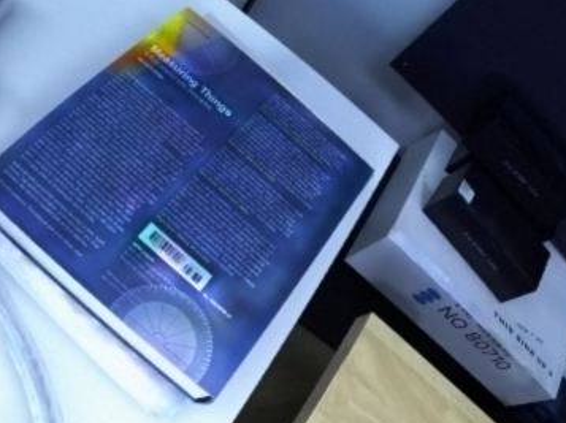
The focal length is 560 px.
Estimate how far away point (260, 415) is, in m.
1.19
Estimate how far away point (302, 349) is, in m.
1.28
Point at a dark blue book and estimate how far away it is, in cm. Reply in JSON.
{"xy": [116, 179], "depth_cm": 37.1}
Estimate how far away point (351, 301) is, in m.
1.09
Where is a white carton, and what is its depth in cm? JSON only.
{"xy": [433, 297], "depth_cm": 80.1}
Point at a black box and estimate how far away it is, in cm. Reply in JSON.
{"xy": [478, 200], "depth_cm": 74.9}
